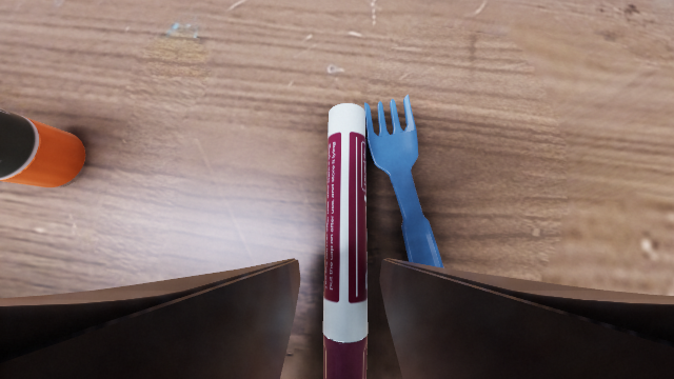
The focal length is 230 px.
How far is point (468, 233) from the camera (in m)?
0.105
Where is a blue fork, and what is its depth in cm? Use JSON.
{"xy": [389, 159], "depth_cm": 10.6}
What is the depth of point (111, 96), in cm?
11.0
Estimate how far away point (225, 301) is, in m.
0.032
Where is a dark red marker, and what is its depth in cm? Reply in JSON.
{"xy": [342, 288], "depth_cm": 8.2}
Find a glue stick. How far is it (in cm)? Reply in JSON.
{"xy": [50, 163], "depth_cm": 9.2}
